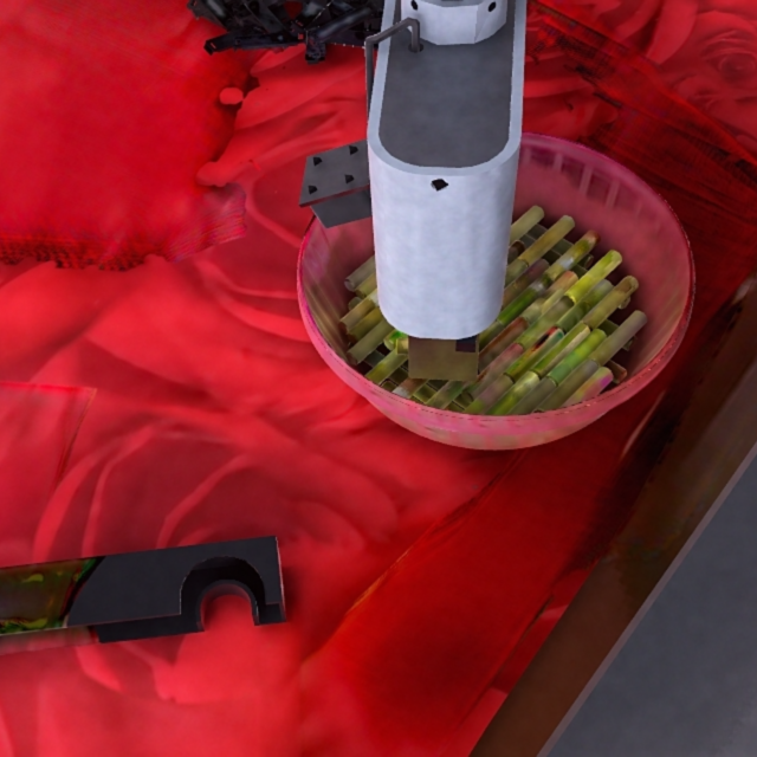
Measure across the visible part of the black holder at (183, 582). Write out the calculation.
Actual span ≈ 3.7 cm
Opposite edges: (33, 563), (44, 650)
Apparent span = sqrt((44 - 33)^2 + (650 - 563)^2) = 88 px
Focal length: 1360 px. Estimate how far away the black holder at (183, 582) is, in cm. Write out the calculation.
Distance from the camera = focal length * actual span / apparent span = 1360 * 3.7 / 88 = 57.2 cm
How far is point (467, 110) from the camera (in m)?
0.435
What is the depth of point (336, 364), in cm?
58.4
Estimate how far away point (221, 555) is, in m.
0.559
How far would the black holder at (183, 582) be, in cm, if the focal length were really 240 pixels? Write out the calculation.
Distance from the camera = focal length * actual span / apparent span = 240 * 3.7 / 88 = 10.1 cm
